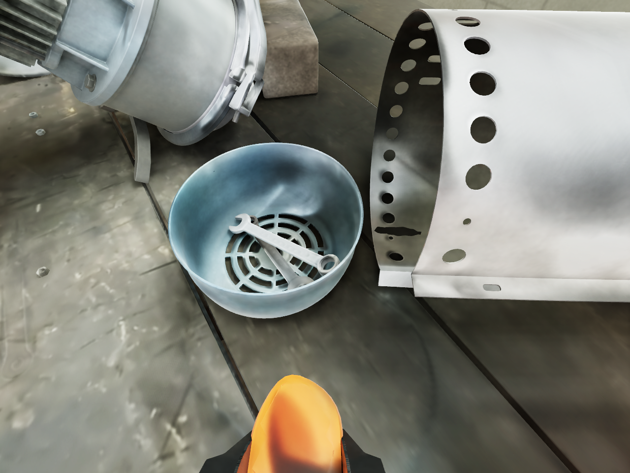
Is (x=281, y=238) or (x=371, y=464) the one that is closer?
(x=371, y=464)

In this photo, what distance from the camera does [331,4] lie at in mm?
614

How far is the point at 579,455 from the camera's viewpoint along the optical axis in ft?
0.643

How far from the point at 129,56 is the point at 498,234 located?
0.281 m

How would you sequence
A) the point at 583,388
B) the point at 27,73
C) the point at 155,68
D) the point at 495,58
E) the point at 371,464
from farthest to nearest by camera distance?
the point at 27,73, the point at 155,68, the point at 583,388, the point at 495,58, the point at 371,464

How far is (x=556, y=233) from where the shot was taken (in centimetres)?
15.2

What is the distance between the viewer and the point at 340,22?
1.847 feet

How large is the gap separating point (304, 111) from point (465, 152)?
30.8cm

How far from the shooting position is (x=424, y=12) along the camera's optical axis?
16.3cm

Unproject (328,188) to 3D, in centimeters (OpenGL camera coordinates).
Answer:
(1.2, 4.3, -27.9)

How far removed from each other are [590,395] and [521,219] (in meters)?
0.166

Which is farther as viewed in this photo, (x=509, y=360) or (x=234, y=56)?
(x=234, y=56)

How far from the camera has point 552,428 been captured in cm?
20.4

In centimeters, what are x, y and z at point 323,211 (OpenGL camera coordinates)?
(0.8, 2.4, -29.5)

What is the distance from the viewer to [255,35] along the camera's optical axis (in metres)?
0.277

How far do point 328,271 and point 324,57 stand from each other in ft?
1.361

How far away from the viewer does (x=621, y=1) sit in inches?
34.00
